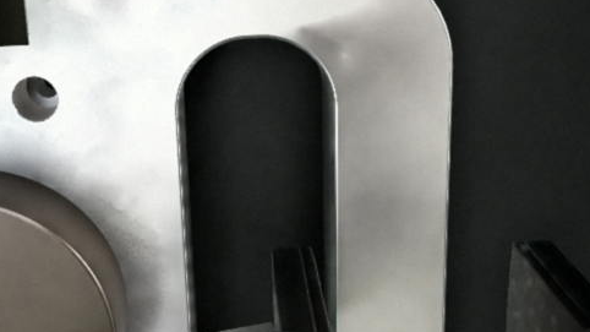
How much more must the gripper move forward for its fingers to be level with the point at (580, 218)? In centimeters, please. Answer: Roughly 2.8 centimeters.
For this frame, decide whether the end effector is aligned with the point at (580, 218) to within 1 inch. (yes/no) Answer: No
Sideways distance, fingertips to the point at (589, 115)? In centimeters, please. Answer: Looks like 4.2 centimeters right.
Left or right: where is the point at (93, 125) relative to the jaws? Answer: Left, judging by the image.
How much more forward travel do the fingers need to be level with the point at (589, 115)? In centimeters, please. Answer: 2.8 centimeters or so.
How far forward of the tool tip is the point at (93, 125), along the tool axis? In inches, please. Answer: Around 0.3 inches forward.
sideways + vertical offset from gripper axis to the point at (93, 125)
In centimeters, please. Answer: Move 5.7 centimeters left and 3.0 centimeters up.
